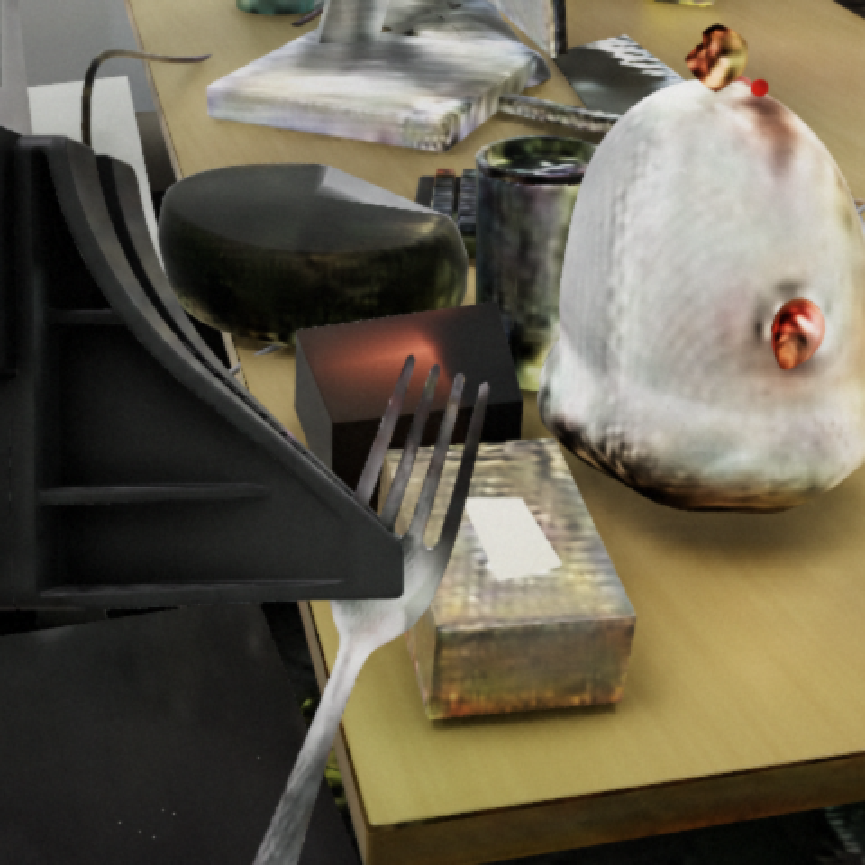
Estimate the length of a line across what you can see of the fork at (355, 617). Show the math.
Physical span ≈ 1.7 cm
Edges: (329, 606), (398, 636)
Apparent span = √((398 − 329)² + (636 − 606)²) = 75 px
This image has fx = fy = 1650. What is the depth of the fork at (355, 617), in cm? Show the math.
Distance from the camera = focal length × physical span ÷ apparent span = 1650 × 1.7 ÷ 75 = 37.4 cm
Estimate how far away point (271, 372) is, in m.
0.982
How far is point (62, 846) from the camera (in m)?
0.651
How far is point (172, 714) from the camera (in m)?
0.727
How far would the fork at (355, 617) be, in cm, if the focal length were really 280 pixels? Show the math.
Distance from the camera = focal length × physical span ÷ apparent span = 280 × 1.7 ÷ 75 = 6.3 cm
